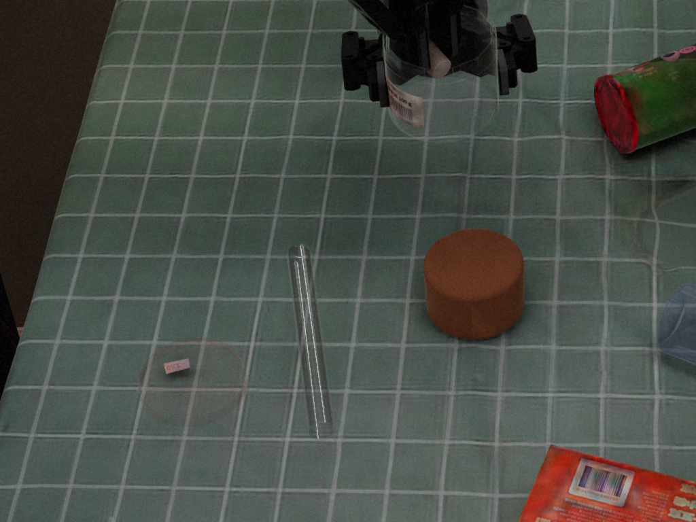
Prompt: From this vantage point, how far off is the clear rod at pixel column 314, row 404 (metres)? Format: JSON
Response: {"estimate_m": 1.54}

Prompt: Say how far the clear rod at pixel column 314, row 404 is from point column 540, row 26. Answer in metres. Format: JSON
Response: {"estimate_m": 0.49}

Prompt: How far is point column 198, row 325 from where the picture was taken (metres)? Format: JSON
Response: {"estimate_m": 1.63}

